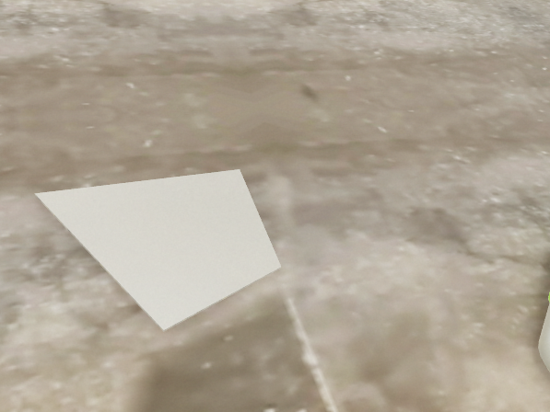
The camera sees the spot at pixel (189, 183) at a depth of 22.6 centimeters.
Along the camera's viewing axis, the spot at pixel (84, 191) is 21.1 centimeters out.
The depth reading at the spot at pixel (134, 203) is 21.2 centimeters.
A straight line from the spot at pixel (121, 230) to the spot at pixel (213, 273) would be 3.7 centimeters long.
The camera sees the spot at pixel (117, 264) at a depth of 19.1 centimeters.
